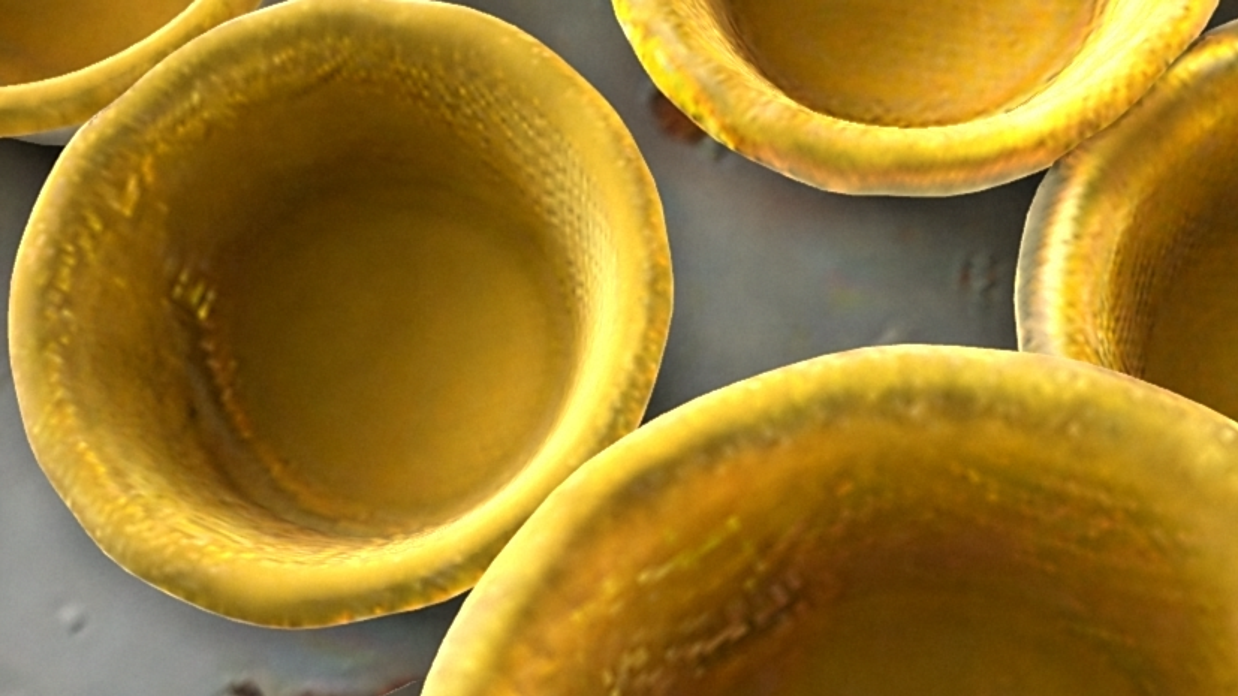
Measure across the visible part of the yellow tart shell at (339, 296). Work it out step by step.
Physical size ≈ 6.3 cm
Edge pixels: (91, 538), (573, 70)
Size in the image = √((573 − 91)² + (538 − 70)²) = 672 px
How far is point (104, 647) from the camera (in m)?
0.169
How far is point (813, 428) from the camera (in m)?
0.107
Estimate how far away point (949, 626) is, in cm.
11.9
